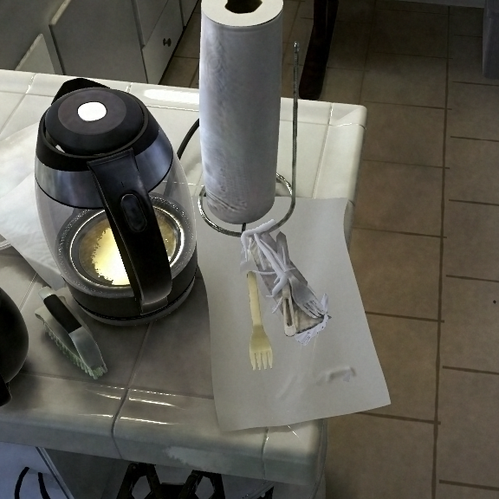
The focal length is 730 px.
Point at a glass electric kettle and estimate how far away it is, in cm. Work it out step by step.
Position in the image: (112, 256)
Endpoints: (82, 78), (142, 317)
Size in the image = sqrt((142 - 82)^2 + (317 - 78)^2) = 246 px
Real size ≈ 25.6 cm
Distance = focal length * real size / size in the image = 730 * 25.6 / 246 = 76.0 cm
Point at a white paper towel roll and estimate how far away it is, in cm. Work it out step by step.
Position in the image: (255, 73)
Endpoints: (199, 110), (279, 112)
Size in the image = sqrt((279 - 199)^2 + (112 - 110)^2) = 80 px
Real size ≈ 9.1 cm
Distance = focal length * real size / size in the image = 730 * 9.1 / 80 = 83.0 cm
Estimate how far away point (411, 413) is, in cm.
179.5
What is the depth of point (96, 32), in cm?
196.6
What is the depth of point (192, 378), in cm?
78.6
